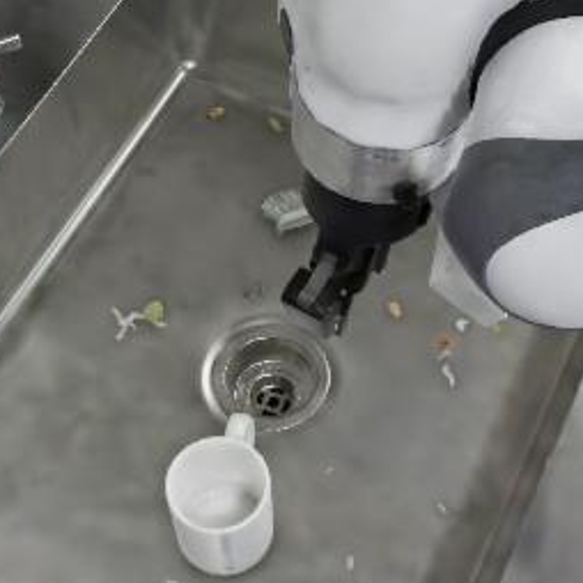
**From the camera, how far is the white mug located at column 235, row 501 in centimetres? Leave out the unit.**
99.4

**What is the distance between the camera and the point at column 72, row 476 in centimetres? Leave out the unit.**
101.8

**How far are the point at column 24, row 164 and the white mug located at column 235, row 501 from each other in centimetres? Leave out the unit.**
36.3

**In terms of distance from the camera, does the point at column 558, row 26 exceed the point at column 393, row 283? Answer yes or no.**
no

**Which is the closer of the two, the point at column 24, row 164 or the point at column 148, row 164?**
point at column 24, row 164

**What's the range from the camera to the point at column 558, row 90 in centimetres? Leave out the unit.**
41.8

